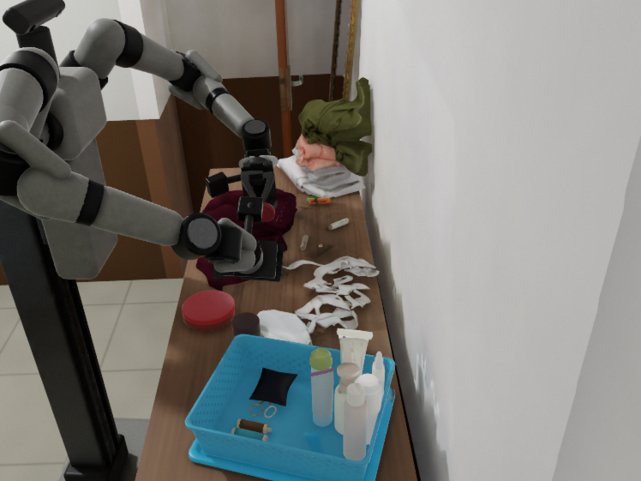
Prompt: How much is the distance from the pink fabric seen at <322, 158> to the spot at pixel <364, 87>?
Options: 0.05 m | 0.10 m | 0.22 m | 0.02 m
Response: 0.22 m

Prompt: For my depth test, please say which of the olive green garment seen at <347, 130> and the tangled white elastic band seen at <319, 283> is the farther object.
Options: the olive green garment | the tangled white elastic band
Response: the olive green garment

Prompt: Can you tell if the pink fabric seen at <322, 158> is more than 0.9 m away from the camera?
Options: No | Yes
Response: Yes

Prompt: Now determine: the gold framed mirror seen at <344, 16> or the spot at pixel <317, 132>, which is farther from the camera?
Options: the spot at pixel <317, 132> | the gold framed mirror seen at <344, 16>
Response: the gold framed mirror seen at <344, 16>

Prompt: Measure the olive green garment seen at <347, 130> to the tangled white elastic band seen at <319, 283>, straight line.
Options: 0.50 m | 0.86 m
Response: 0.50 m

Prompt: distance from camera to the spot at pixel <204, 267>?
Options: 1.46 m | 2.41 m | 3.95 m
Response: 1.46 m

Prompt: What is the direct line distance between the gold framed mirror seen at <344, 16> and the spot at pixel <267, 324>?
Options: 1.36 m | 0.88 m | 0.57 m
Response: 1.36 m

